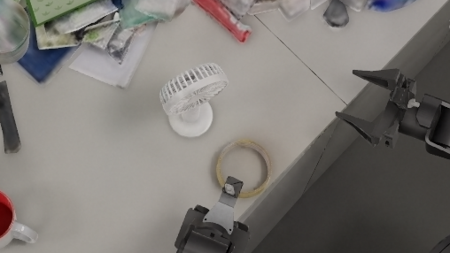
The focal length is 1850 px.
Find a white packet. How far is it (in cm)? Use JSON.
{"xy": [85, 18], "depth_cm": 301.7}
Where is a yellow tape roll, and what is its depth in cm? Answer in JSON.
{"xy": [219, 175], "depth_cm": 293.8}
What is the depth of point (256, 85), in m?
3.018
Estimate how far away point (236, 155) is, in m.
2.980
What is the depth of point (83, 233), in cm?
293.2
